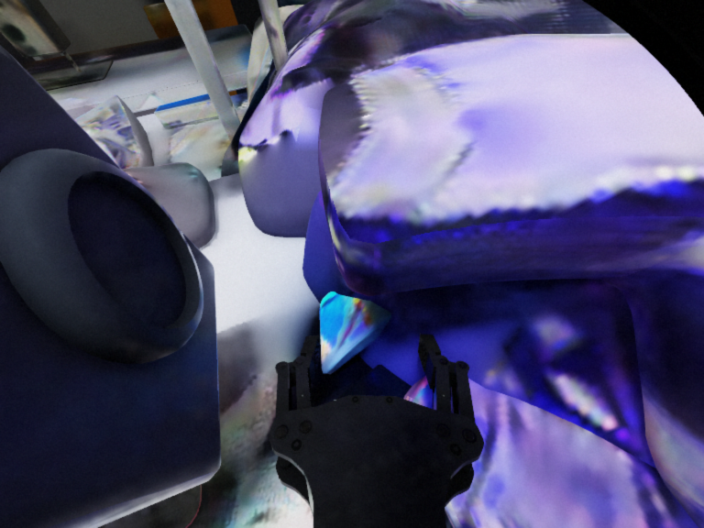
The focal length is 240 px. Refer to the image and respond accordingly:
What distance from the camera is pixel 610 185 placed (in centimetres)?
8.4

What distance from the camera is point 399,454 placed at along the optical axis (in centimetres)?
9.4

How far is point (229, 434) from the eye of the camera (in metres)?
0.190

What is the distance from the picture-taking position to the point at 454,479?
0.104 meters

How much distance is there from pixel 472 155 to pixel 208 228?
30.1 cm

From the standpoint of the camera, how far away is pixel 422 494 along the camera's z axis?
8.2cm

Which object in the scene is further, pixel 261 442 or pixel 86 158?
pixel 261 442

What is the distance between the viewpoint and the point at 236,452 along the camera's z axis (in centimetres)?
18.4

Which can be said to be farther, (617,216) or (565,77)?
(565,77)

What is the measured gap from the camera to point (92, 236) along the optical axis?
72 mm

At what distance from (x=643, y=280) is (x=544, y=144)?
76 millimetres

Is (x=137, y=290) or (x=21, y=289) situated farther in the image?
(x=137, y=290)

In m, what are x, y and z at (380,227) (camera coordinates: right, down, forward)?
(0.011, -0.014, 0.093)

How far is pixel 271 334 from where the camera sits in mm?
234

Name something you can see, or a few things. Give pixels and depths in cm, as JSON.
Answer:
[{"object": "black hand wheel", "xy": [66, 227], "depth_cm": 6.0}, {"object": "thread stand", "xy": [279, 57], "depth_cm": 27.4}]

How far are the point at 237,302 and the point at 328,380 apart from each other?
12.8 centimetres

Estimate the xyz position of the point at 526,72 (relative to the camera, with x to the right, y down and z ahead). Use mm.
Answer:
(119, -131, 163)

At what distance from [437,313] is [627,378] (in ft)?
0.326
